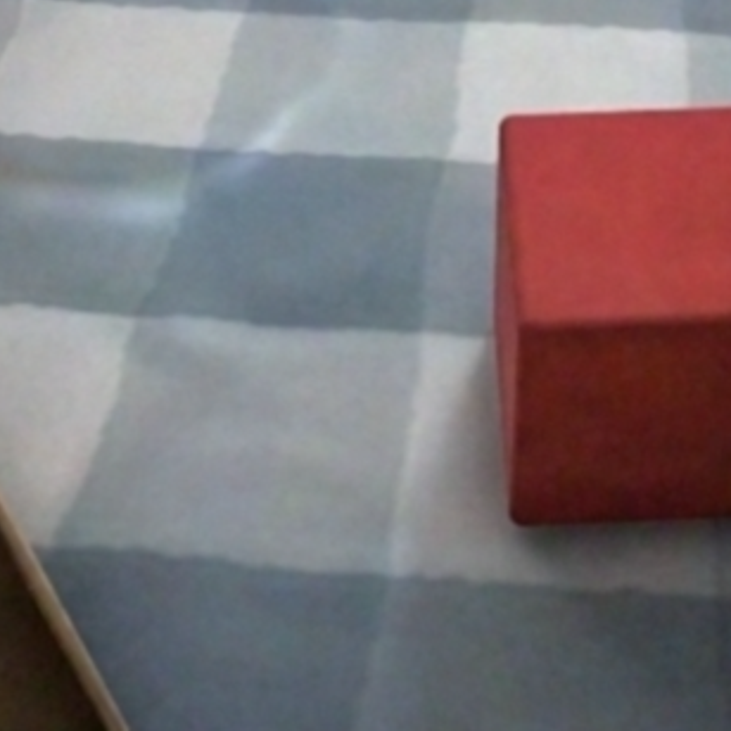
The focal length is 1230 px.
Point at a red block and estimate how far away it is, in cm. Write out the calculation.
Position in the image: (618, 407)
Edge pixels: (674, 109), (691, 519)
Size in the image = sqrt((691 - 674)^2 + (519 - 109)^2) = 410 px
Real size ≈ 6.7 cm
Depth = focal length * real size / size in the image = 1230 * 6.7 / 410 = 20.1 cm
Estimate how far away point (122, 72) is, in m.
0.293
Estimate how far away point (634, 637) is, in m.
0.194
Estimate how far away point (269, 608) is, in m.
0.197
